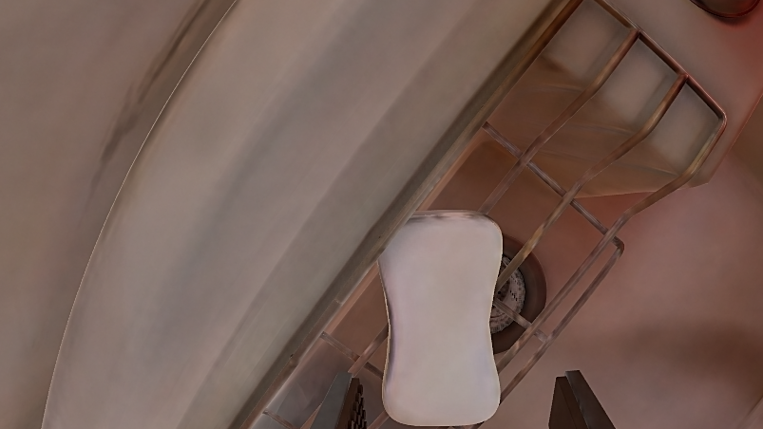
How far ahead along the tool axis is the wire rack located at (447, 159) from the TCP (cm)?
3.5cm ahead.
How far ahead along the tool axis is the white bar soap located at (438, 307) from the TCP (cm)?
4.1cm ahead.
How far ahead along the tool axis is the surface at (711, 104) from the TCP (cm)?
3.9cm ahead.
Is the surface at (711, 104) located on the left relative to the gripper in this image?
no
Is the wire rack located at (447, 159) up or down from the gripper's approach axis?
Move up.
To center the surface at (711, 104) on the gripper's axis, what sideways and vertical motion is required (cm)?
The gripper should go 9.6cm right and 9.0cm up.
